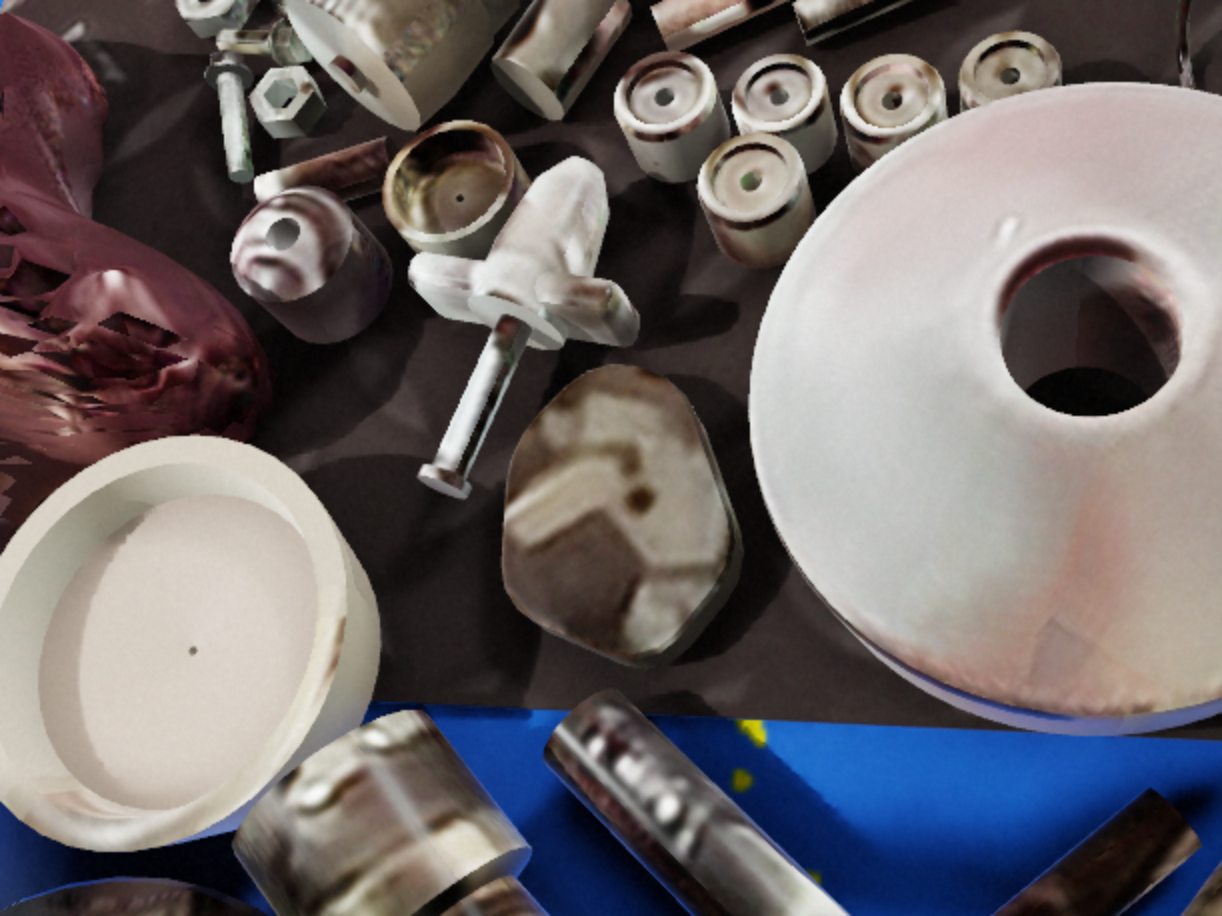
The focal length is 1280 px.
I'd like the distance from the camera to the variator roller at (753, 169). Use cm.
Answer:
24.2
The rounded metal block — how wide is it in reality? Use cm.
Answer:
4.9
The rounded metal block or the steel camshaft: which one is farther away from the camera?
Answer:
rounded metal block
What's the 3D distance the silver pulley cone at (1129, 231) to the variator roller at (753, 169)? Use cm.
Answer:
7.7
